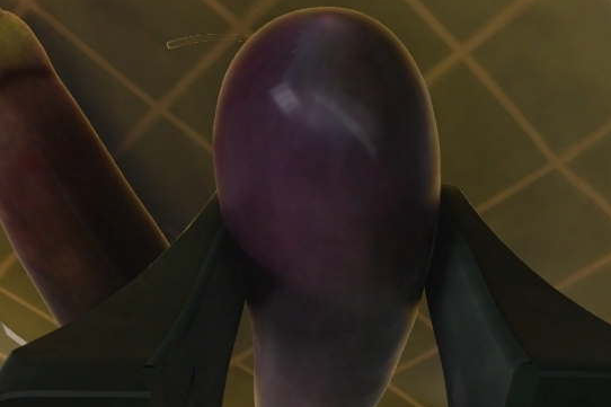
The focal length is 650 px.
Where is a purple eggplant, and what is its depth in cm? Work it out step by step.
Position in the image: (342, 264)
Opposite edges: (231, 236), (439, 210)
Size in the image = √((439 − 231)² + (236 − 210)²) = 210 px
Actual size ≈ 3.9 cm
Depth = focal length × actual size ÷ size in the image = 650 × 3.9 ÷ 210 = 12.1 cm
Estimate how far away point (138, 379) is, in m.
0.079
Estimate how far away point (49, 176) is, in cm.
17.4
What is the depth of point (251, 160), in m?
0.106
